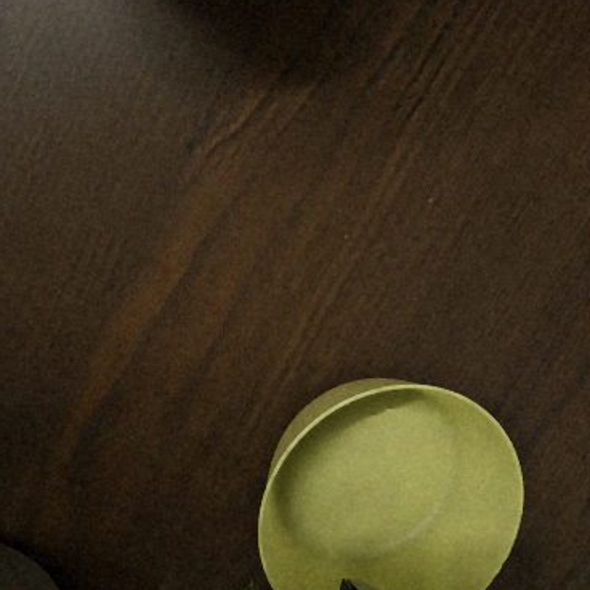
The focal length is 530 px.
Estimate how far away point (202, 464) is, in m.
0.26
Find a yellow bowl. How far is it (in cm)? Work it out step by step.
Location: (335, 483)
Opposite edges: (267, 482), (512, 543)
Size in the image = √((512 - 267)² + (543 - 482)²) = 252 px
Real size ≈ 11.6 cm
Depth = focal length · real size / size in the image = 530 · 11.6 / 252 = 24.4 cm
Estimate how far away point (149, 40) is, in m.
0.22
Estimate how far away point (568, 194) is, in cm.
26.9
